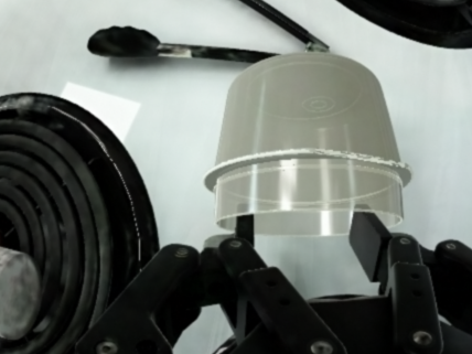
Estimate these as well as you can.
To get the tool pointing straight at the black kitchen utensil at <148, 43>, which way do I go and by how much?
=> The move is 0.091m left and 0.087m up.
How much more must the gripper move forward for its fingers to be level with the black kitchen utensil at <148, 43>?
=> 0.074m forward.
